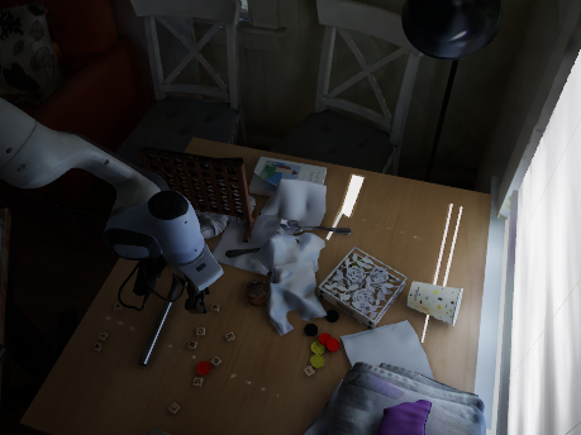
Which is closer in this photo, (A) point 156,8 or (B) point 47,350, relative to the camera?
(B) point 47,350

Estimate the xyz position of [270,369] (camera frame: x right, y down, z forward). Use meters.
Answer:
(-0.045, 0.333, 1.181)

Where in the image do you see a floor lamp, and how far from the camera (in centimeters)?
(446, 15), 105.4 centimeters

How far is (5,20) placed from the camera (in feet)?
6.89

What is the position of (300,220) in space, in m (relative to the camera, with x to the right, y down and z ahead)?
(0.027, 0.008, 1.427)

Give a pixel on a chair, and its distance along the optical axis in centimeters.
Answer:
(201, 8), 190.7 centimeters

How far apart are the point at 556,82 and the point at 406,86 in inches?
30.14

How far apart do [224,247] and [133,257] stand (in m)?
0.40

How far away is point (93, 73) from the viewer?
79.25 inches

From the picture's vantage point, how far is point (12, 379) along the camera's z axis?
6.447 feet

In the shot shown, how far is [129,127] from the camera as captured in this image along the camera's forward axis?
2331 millimetres

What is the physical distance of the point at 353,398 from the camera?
1040 millimetres

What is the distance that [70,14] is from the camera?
2.08 meters

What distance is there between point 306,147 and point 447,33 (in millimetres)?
935

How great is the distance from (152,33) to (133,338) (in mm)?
1245

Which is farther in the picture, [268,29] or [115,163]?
[268,29]

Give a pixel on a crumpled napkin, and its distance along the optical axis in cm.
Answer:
[298, 285], 129.3 cm

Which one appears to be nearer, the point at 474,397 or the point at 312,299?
the point at 474,397

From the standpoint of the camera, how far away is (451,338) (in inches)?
47.66

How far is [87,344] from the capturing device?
1.23m
